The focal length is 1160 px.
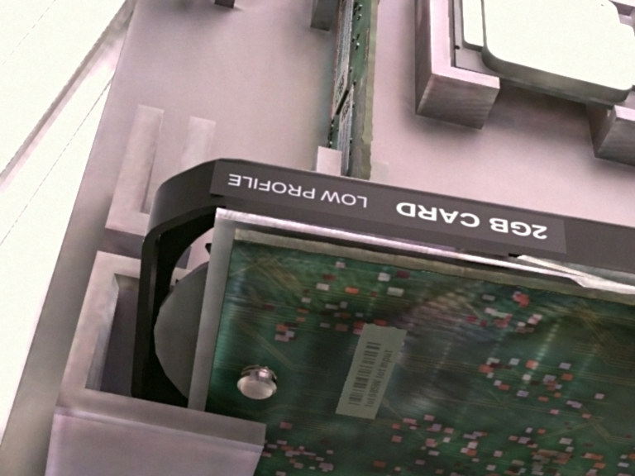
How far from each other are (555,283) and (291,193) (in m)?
0.035

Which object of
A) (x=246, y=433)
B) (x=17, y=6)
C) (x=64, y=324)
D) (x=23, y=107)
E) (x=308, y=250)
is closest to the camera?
(x=308, y=250)

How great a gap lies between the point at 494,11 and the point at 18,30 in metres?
0.121

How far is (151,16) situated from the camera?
290 mm

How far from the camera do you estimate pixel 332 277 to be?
0.143 metres

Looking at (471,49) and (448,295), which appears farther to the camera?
(471,49)

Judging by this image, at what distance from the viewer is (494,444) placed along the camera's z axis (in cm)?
16.8

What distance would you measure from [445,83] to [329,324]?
143 millimetres

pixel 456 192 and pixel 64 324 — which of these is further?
pixel 456 192

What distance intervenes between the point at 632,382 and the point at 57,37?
0.184 metres

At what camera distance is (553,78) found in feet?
0.948

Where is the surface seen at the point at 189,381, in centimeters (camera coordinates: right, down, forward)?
(-1.9, 2.1, 17.2)

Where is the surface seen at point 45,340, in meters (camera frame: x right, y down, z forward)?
(-0.050, 0.019, 0.214)

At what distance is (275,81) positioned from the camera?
0.284m

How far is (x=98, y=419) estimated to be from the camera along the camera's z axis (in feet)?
0.520

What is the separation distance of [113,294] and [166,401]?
20 mm

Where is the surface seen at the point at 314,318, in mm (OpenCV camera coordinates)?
(0, 10, 149)

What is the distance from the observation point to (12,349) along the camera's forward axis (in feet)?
0.721

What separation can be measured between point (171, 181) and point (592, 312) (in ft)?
0.185

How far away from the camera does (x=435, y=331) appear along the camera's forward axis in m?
0.149

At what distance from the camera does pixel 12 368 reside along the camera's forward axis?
217 millimetres

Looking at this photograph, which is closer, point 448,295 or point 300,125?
point 448,295

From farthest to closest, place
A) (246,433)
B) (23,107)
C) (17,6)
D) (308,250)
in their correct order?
(17,6)
(23,107)
(246,433)
(308,250)
